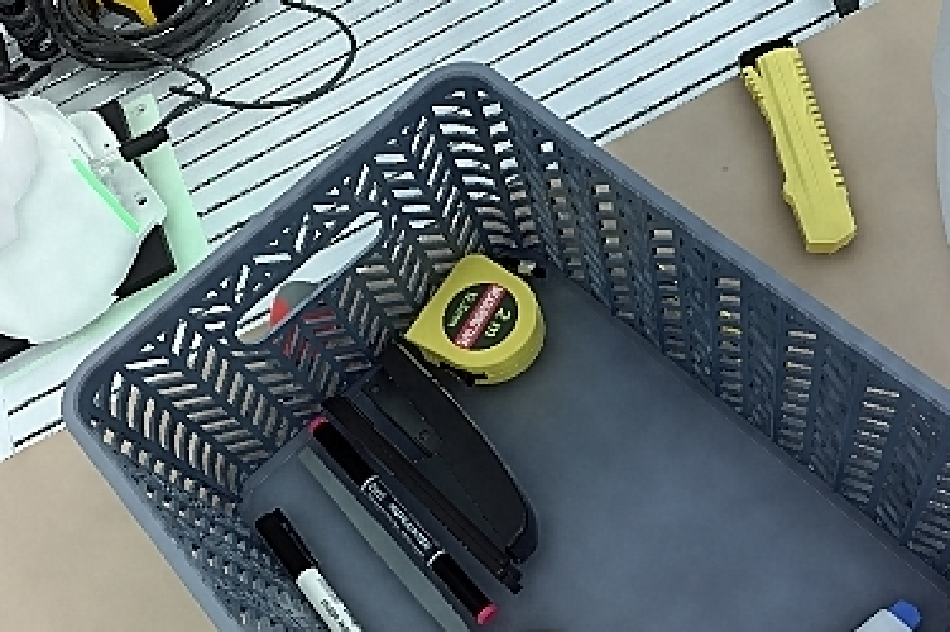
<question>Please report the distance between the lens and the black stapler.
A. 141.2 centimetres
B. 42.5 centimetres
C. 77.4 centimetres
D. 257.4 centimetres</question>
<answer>B</answer>
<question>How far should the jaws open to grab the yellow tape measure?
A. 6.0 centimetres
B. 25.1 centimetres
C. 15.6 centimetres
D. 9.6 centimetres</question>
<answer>A</answer>
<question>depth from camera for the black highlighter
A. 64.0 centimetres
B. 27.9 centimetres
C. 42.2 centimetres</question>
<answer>C</answer>
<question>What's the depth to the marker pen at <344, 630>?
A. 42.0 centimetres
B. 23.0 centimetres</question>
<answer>A</answer>
